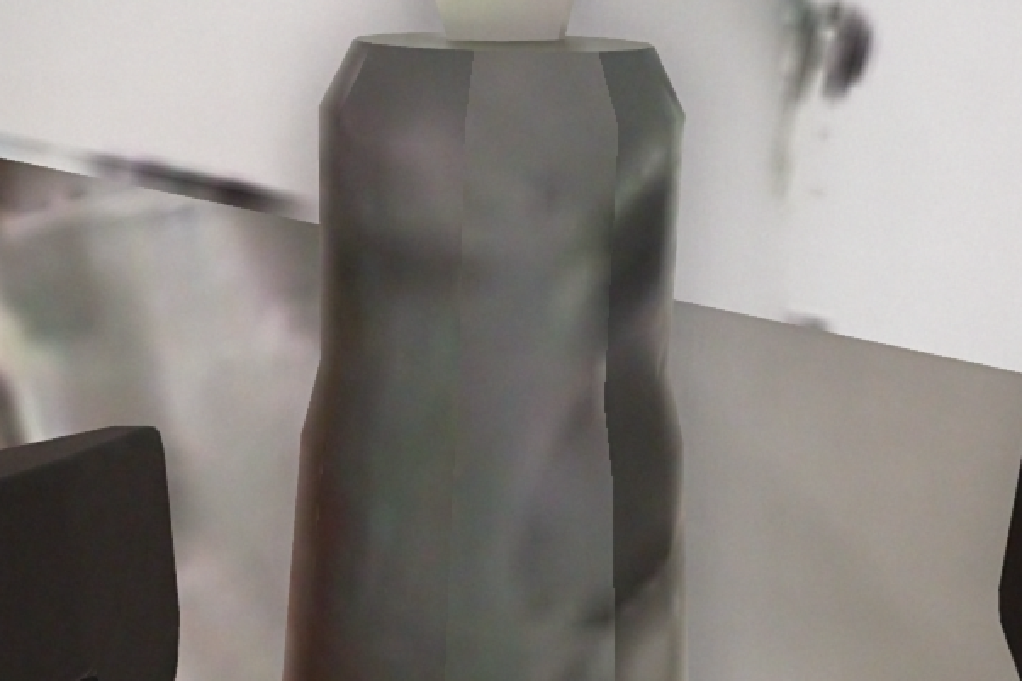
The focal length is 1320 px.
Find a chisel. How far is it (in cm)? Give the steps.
Position in the image: (486, 663)
Edges: (319, 317), (672, 317)
Span in pixels = 672 - 319 = 353 px
True span ≈ 2.6 cm
Distance = focal length × true span / span in pixels = 1320 × 2.6 / 353 = 9.7 cm
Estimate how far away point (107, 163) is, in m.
0.123
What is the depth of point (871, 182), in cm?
10.9
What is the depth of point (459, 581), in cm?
9.1
